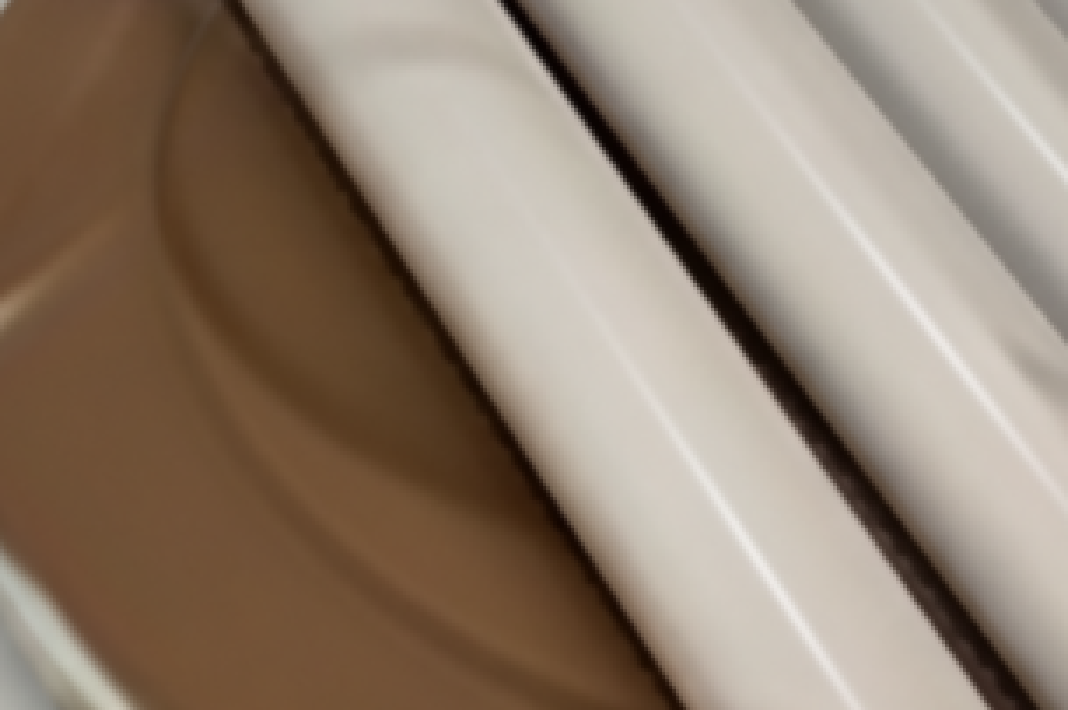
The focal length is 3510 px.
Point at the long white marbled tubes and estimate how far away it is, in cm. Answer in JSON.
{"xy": [414, 64], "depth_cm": 57.6}
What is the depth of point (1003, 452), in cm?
53.4
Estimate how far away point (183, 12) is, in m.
0.637
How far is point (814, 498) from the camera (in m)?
0.524
